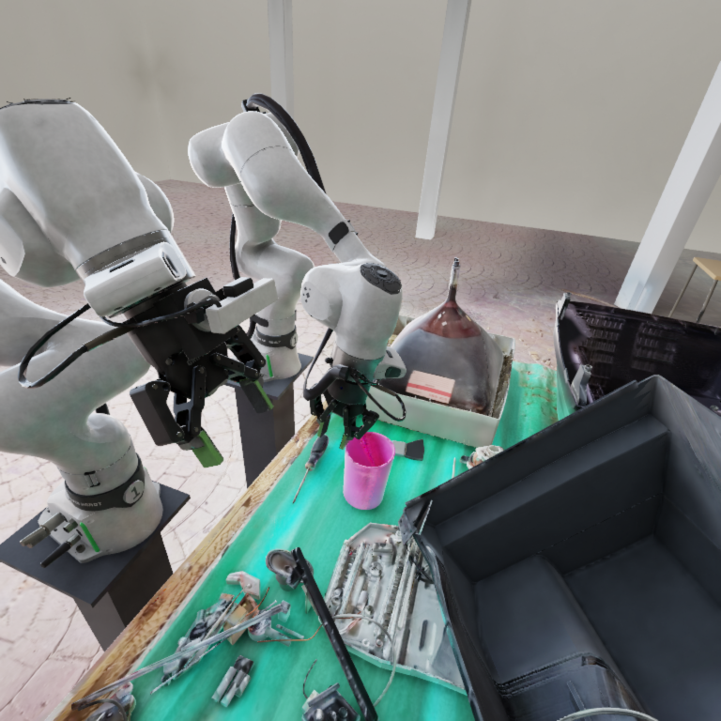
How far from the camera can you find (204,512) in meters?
1.747

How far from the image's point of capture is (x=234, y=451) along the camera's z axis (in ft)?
6.769

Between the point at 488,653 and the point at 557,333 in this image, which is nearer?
the point at 488,653

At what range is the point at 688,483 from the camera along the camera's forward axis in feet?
2.001

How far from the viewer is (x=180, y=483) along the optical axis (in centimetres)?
186.8

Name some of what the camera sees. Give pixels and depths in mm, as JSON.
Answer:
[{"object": "pink cup", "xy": [361, 467], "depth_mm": 802}, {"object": "small black component", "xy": [317, 710], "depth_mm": 550}, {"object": "long black bar", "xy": [325, 614], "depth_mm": 638}, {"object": "long thin grey strip", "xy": [284, 612], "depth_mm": 644}, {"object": "grey cable", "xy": [626, 712], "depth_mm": 501}]

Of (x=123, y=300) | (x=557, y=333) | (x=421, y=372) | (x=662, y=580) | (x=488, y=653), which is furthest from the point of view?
(x=421, y=372)

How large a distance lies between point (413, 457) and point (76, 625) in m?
1.293

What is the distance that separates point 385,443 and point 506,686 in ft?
1.445

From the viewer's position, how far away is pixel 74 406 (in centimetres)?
58.1

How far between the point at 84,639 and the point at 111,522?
968 millimetres

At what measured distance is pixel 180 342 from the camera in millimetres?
373

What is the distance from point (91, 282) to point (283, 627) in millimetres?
589

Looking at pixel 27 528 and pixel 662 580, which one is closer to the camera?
pixel 662 580

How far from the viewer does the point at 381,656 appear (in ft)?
2.053

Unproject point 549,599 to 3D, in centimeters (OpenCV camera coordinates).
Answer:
(30.2, 38.1, 64.9)

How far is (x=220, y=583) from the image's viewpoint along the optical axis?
729 mm

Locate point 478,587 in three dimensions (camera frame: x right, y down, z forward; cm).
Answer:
(20.8, 39.9, 71.7)
